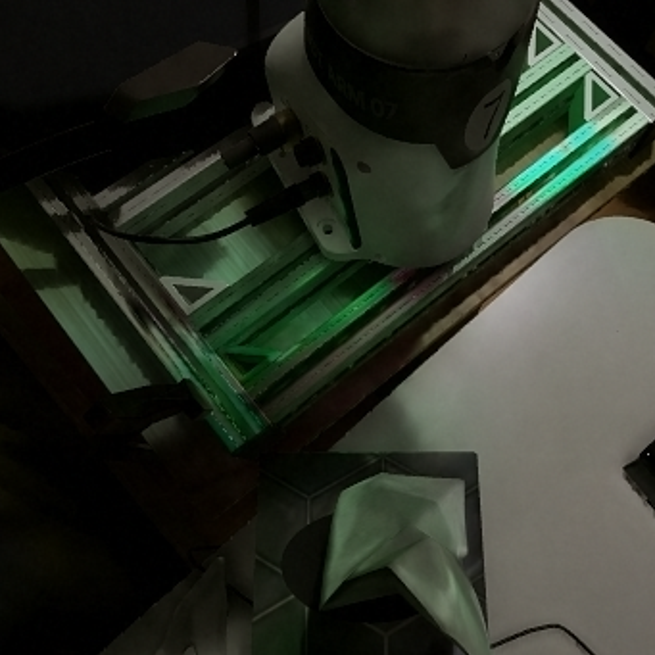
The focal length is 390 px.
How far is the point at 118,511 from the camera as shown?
0.853m

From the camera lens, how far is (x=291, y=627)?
0.158 metres

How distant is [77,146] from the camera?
1.181ft

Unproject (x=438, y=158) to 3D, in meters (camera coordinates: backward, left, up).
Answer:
(-0.251, -0.071, 0.092)

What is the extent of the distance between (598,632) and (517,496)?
0.120 meters

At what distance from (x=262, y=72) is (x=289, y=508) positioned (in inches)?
13.80

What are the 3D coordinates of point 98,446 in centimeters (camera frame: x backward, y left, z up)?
(-30.0, 16.0, -9.5)

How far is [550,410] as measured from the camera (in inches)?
11.69

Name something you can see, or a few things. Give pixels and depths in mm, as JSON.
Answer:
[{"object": "tissue", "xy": [398, 527], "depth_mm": 130}]

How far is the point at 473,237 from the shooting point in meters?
0.325

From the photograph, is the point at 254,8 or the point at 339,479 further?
the point at 254,8

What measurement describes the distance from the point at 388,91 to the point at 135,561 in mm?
883

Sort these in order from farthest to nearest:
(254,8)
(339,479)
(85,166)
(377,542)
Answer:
(85,166) → (254,8) → (339,479) → (377,542)

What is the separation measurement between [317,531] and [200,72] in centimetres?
31.1

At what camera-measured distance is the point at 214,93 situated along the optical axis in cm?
38.7

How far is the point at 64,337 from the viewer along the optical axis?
4.193 feet

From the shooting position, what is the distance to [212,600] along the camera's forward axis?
0.273 metres

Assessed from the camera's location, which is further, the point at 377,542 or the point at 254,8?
the point at 254,8
